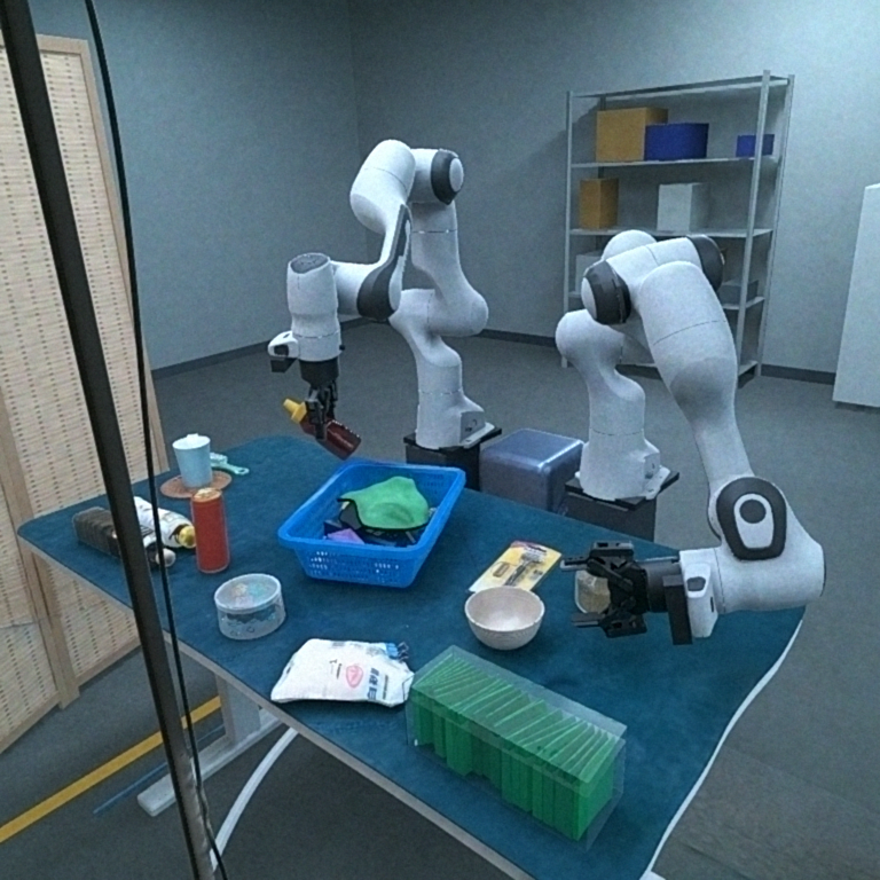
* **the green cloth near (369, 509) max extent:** 15.4cm.
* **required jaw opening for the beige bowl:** 11.2cm.
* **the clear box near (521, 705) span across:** 13.7cm.
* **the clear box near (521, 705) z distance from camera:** 84.1cm.
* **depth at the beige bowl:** 115.2cm.
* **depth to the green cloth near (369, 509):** 131.1cm.
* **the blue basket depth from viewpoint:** 122.4cm.
